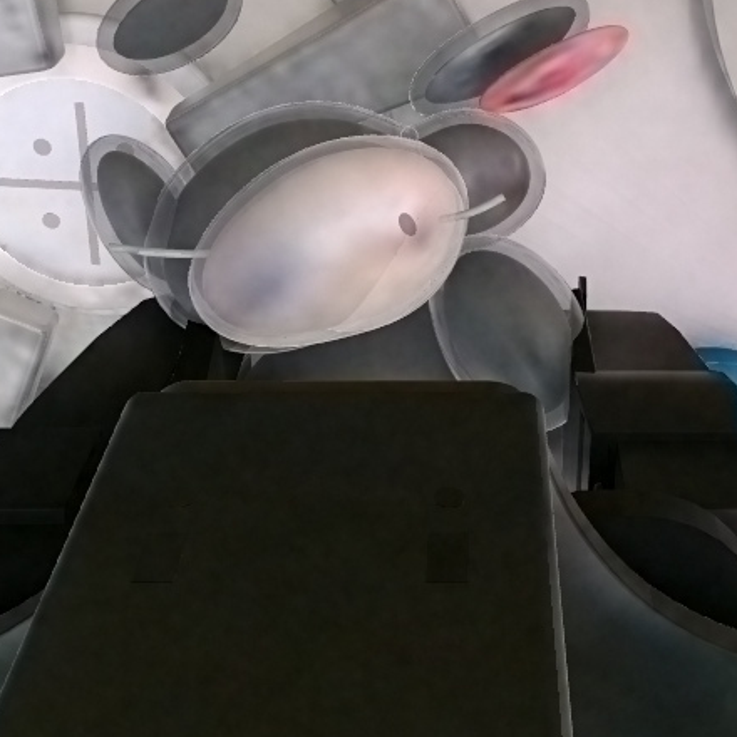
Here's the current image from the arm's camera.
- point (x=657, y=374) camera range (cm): 13
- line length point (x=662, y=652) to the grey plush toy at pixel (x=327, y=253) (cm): 5
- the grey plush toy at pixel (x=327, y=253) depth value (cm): 12
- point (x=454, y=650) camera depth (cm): 6
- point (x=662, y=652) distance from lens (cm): 9
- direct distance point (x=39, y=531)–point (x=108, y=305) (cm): 11
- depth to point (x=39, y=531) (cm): 11
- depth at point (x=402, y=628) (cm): 6
